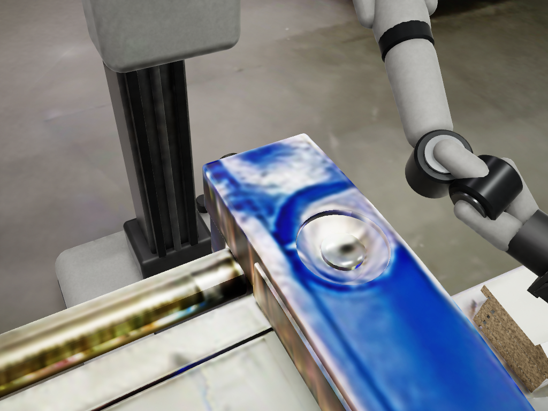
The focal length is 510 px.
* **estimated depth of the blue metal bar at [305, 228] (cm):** 27
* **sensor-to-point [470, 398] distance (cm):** 21
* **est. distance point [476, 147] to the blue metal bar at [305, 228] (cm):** 163
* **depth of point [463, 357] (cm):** 22
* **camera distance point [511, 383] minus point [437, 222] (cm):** -128
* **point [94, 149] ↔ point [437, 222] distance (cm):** 109
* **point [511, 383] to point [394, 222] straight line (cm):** 129
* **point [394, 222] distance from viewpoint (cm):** 148
